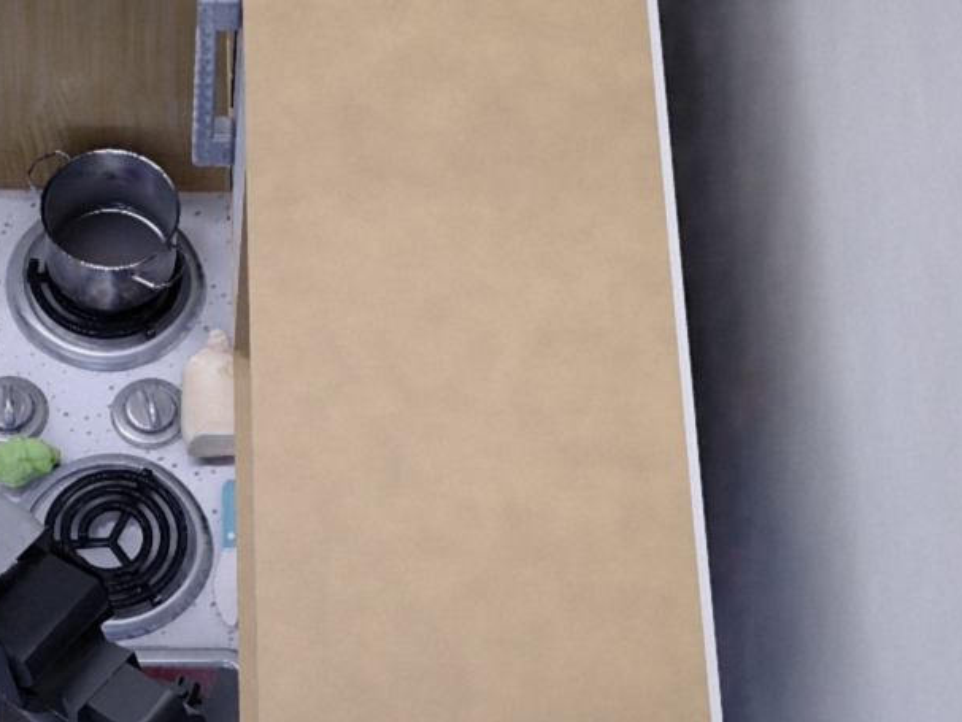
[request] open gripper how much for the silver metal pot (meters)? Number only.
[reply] 0.09
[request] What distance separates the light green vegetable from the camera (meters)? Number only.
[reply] 2.18
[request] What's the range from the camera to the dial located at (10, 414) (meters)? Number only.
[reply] 2.21
